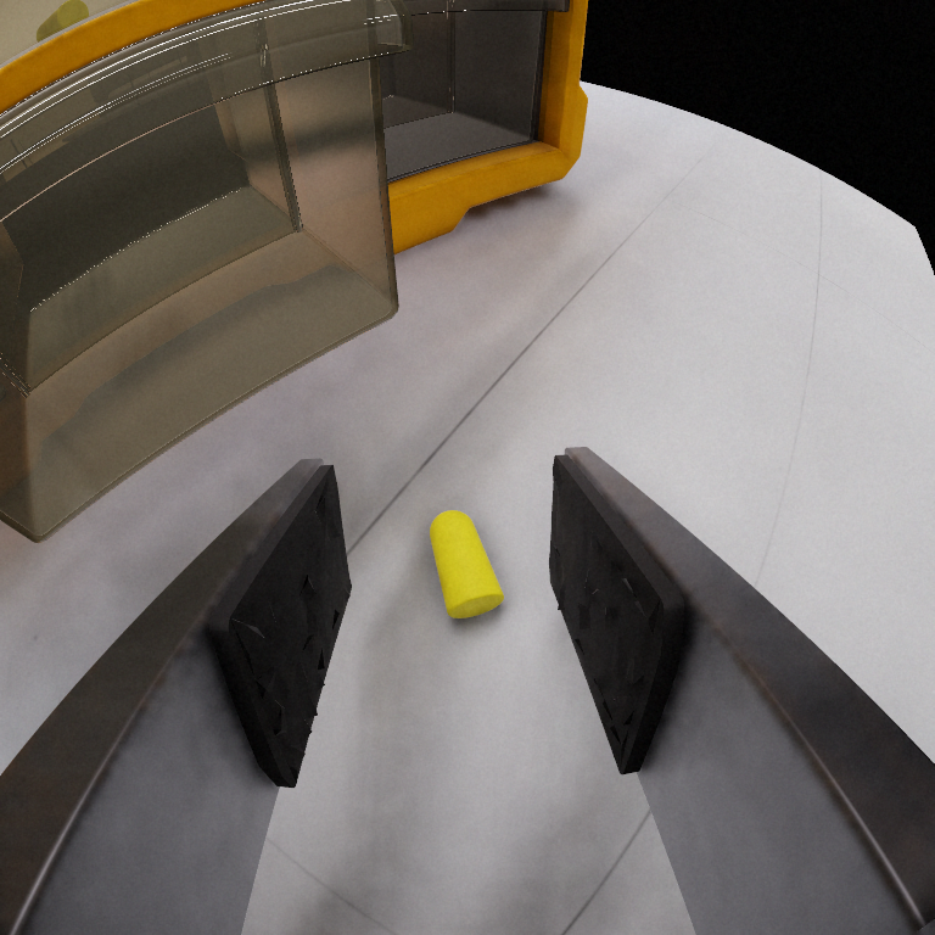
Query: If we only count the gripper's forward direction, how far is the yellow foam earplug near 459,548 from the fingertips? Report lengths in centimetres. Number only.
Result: 1.8
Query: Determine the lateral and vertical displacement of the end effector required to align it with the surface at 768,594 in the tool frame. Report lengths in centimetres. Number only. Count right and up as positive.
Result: [+8.3, -3.0]
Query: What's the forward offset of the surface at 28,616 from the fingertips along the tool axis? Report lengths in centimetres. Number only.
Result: 1.2
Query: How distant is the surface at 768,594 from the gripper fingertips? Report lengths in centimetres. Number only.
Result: 8.9
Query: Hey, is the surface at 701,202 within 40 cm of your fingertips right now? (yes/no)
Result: yes
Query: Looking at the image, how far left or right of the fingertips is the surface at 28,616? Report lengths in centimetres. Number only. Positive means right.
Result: -12.9
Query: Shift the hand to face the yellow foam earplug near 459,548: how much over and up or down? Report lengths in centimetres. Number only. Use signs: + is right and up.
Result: [+0.3, -1.4]
